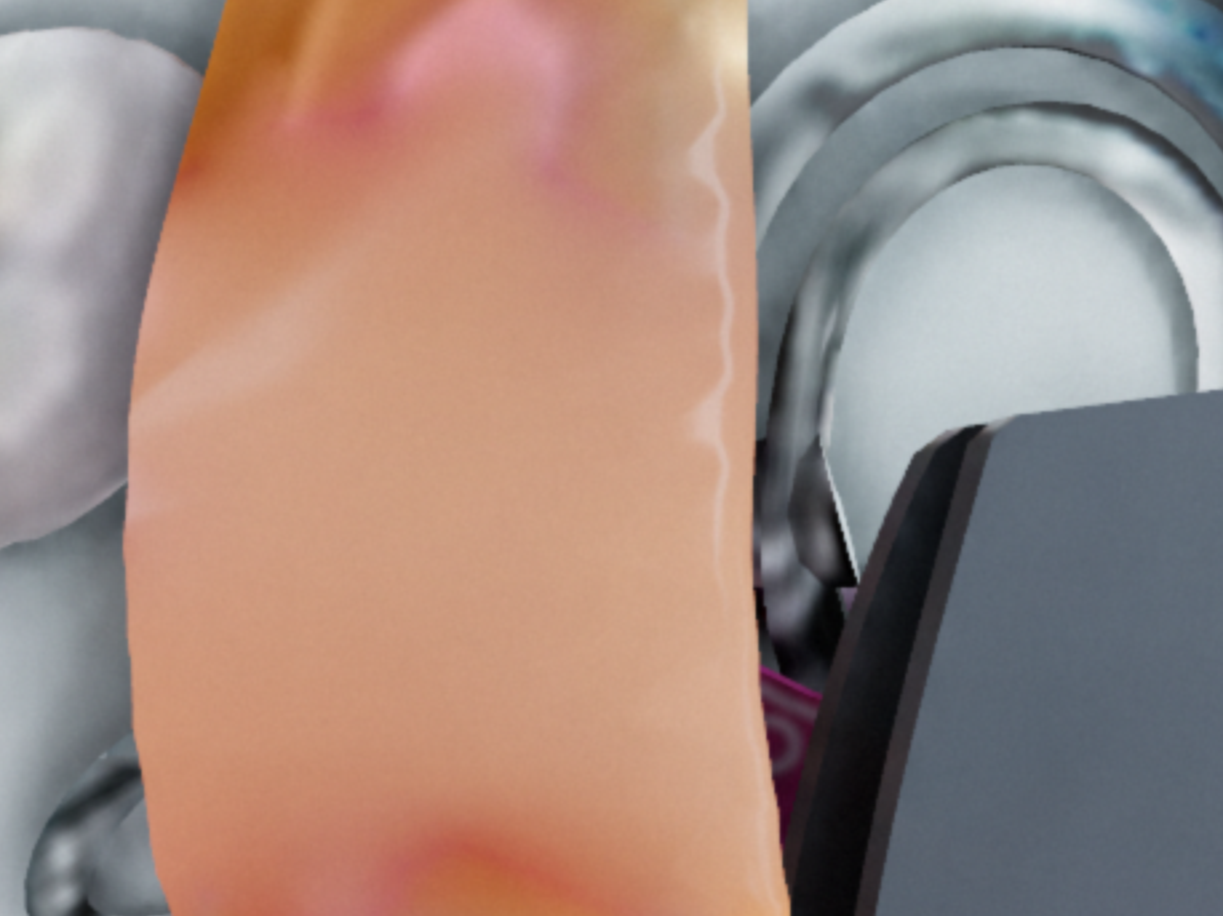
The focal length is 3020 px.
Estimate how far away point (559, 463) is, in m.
0.12
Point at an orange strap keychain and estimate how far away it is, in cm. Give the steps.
Position in the image: (425, 231)
Edges: (123, 534), (749, 522)
Apparent span = sqrt((749 - 123)**2 + (534 - 522)**2) = 626 px
True span ~ 2.6 cm
Distance = focal length * true span / apparent span = 3020 * 2.6 / 626 = 12.5 cm
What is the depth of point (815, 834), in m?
0.13
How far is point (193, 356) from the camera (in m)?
0.12
